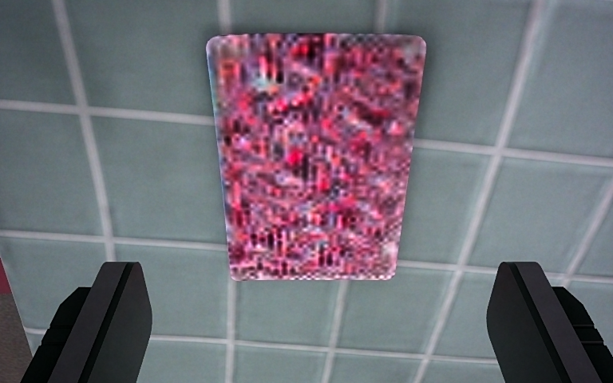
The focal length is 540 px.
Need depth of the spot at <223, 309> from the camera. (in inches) It's 7.9 inches away.
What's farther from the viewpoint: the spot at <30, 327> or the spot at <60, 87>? The more distant is the spot at <30, 327>.
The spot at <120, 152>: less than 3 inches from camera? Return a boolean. False
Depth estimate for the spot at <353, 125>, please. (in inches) Its depth is about 6.1 inches.
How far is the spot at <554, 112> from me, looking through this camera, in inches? It's about 6.1 inches away.
